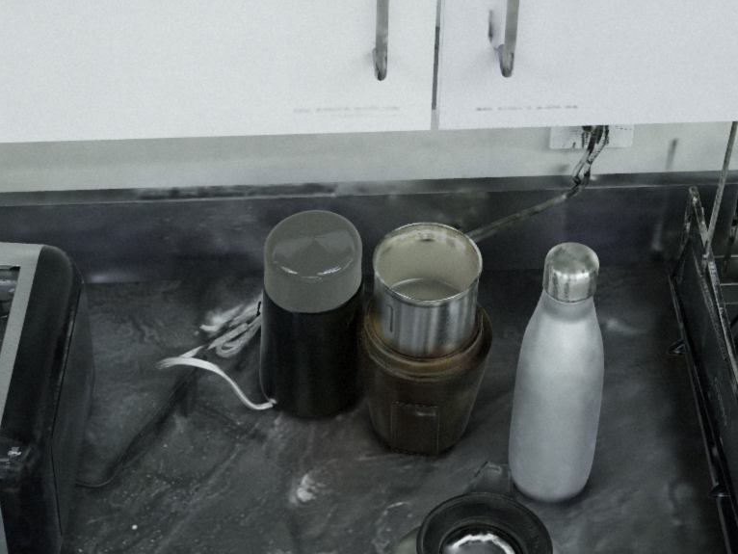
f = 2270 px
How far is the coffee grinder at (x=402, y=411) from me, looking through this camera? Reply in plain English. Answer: That's 1.88m.
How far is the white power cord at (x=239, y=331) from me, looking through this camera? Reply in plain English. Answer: That's 2.00m.
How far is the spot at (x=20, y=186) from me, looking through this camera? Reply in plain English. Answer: That's 2.00m.
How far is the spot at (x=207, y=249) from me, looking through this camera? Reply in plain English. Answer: That's 2.05m.
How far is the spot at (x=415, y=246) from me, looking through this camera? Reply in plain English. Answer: That's 1.87m.
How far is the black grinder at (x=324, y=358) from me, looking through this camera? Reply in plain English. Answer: That's 1.91m.
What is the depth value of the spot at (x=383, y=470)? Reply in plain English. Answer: Maybe 1.93m.
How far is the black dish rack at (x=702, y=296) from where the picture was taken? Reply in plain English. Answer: The depth is 1.91m.
